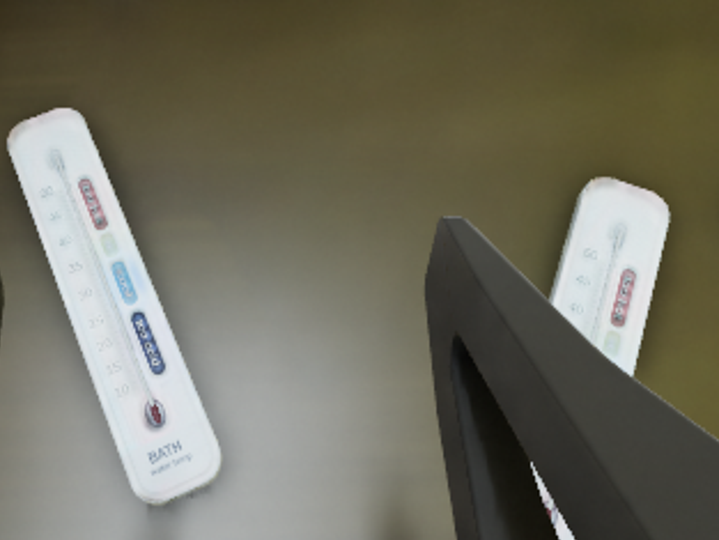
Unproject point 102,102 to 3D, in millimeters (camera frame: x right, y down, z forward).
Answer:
(-98, -64, 324)

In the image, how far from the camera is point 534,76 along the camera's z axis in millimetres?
348

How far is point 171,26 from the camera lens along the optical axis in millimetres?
339

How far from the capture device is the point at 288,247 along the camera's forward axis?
31.4 cm

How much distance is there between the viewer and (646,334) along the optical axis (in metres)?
0.319

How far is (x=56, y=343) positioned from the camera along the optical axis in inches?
11.55

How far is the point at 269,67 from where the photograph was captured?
0.337 m

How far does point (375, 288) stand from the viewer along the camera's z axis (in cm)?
31.3

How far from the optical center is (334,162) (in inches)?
12.87

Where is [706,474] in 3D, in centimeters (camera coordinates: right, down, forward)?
(2.5, 1.5, 7.3)

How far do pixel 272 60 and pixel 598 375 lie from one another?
0.276 meters

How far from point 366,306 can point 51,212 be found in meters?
0.115

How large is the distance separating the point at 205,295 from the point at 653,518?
0.248 meters

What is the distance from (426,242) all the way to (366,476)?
0.273 feet

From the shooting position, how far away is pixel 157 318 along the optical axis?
29.1 cm

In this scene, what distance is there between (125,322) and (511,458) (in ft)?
0.670

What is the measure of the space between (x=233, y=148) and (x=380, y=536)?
0.466 feet

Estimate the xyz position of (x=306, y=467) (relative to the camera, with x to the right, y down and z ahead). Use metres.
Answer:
(-0.018, 0.062, 0.291)
